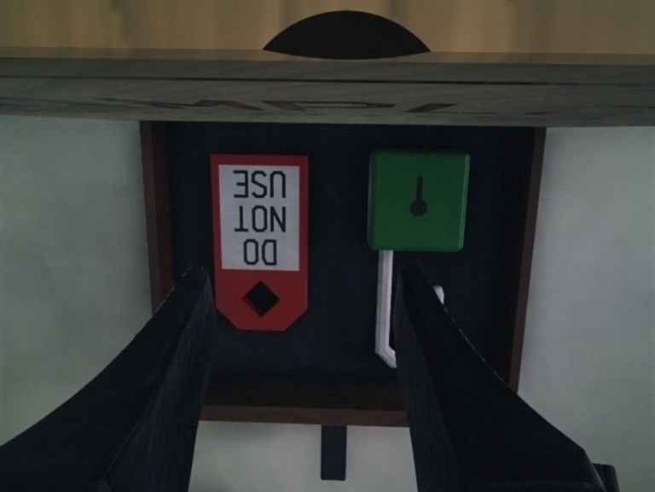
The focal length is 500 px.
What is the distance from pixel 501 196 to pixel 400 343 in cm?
8.9

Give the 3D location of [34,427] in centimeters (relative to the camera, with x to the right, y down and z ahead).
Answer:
(-5.0, 3.1, 8.7)

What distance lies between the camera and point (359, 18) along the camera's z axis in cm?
13.7

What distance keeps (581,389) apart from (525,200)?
9.8 centimetres

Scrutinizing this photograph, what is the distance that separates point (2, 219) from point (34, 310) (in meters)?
0.04

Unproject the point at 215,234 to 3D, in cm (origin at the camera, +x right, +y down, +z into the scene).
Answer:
(-4.3, -0.4, 19.3)

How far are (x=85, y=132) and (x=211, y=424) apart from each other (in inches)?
5.40

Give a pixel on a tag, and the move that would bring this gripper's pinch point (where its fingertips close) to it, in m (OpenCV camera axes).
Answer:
(258,183), offset (-0.019, -0.036, 0.047)

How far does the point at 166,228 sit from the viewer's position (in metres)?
0.19

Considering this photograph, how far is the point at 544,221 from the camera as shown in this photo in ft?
0.67

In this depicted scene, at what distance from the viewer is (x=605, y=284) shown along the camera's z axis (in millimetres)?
209

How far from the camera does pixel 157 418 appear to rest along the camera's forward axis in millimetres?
96

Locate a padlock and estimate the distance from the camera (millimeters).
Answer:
[424, 210], 177 millimeters

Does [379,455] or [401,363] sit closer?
[401,363]

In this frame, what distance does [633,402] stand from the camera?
8.69 inches

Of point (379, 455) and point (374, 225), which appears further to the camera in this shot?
point (379, 455)

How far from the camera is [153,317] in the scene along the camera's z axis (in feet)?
0.38

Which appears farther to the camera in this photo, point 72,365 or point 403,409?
point 72,365

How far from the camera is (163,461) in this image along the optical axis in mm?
100
